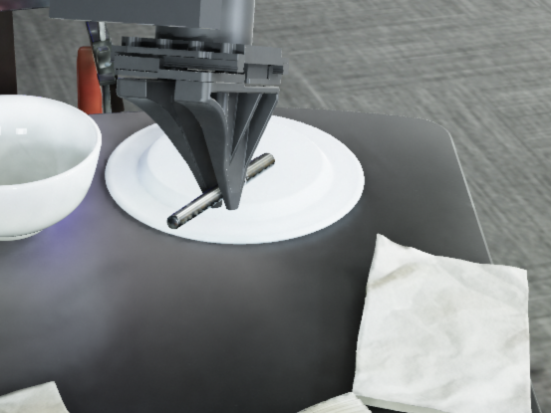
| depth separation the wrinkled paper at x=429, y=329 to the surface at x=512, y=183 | 157 cm |
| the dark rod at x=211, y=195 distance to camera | 88 cm |
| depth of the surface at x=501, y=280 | 98 cm |
